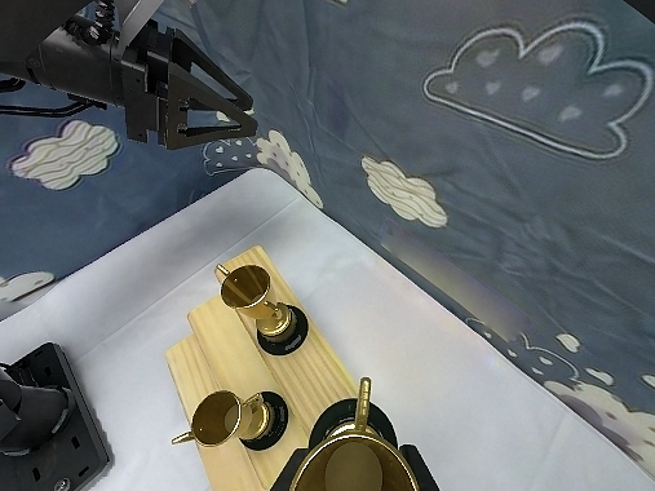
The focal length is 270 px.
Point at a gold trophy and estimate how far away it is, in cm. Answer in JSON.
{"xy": [345, 483], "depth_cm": 9.6}
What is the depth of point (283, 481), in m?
0.070
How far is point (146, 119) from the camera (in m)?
0.219
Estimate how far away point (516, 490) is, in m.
0.303
